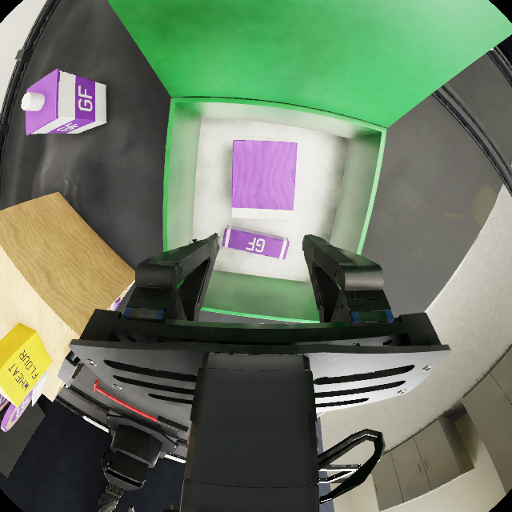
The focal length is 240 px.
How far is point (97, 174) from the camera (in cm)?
23.2
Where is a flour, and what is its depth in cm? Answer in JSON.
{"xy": [30, 350], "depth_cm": 15.6}
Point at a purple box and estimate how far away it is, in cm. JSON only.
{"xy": [251, 197], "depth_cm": 19.3}
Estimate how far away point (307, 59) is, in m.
0.084
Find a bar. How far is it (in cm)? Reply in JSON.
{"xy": [262, 244], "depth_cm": 22.9}
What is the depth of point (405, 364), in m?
0.066
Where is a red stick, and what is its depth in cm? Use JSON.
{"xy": [161, 420], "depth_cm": 41.7}
